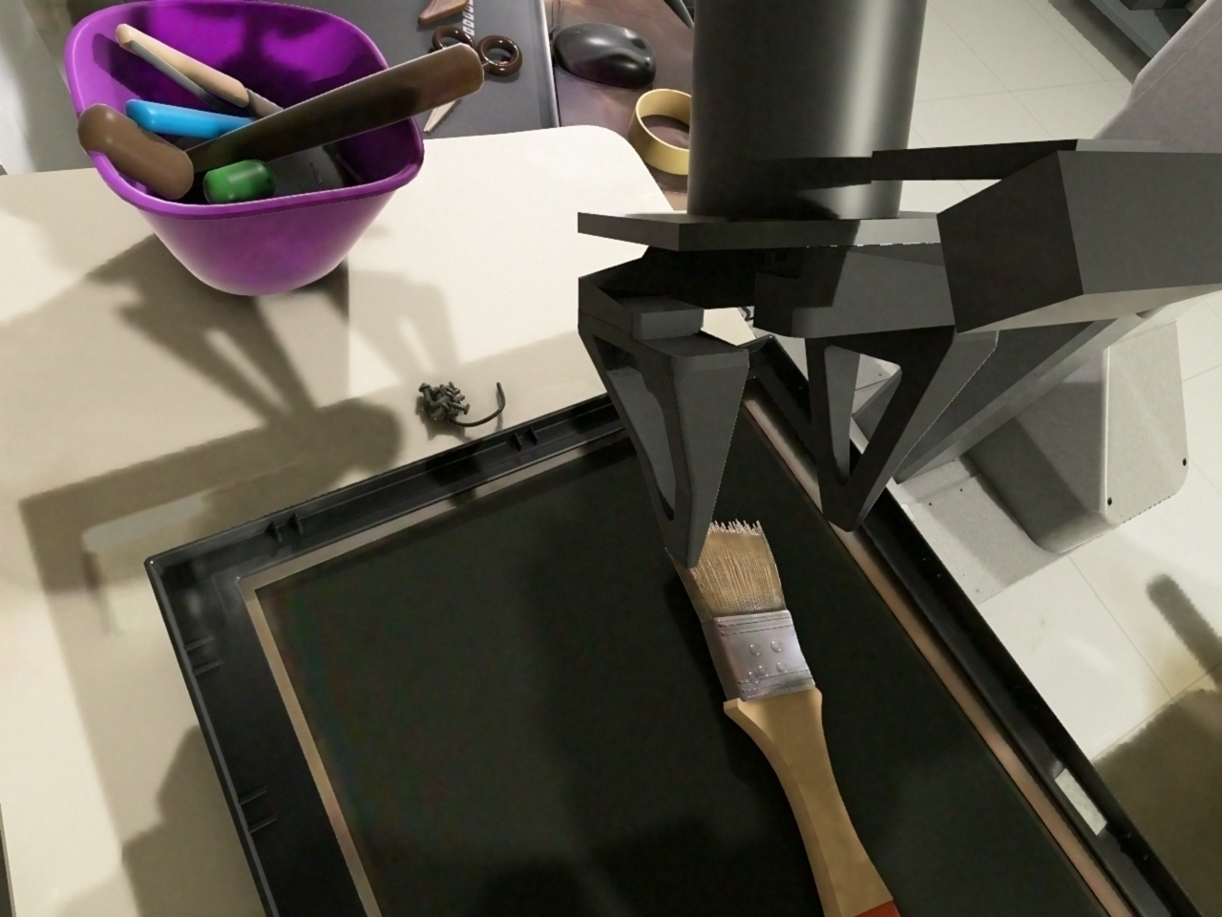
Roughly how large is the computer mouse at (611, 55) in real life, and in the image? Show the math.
Physical size: about 10.0 cm
Opposite edges: (553, 41), (656, 66)
Size in the image = sqrt((656 - 553)^2 + (66 - 41)^2) = 106 px
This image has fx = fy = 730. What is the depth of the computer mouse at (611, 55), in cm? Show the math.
Distance from the camera = focal length * physical size / size in the image = 730 * 10.0 / 106 = 68.9 cm
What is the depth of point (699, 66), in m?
0.185
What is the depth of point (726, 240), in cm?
16.3
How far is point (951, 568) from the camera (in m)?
0.987
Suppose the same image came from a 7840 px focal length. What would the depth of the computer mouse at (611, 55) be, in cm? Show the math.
Distance from the camera = focal length * physical size / size in the image = 7840 * 10.0 / 106 = 739.6 cm
